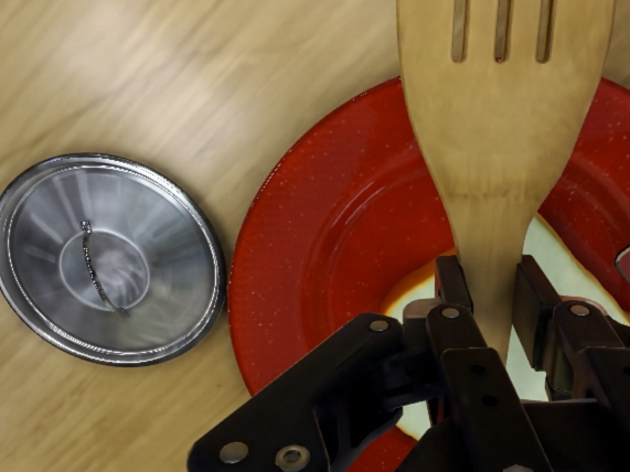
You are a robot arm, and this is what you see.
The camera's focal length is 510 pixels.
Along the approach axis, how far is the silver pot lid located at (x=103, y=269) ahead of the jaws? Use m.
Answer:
0.090 m ahead.
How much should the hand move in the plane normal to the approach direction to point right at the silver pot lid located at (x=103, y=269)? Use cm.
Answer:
Shift 18.4 cm left and 3.9 cm down.
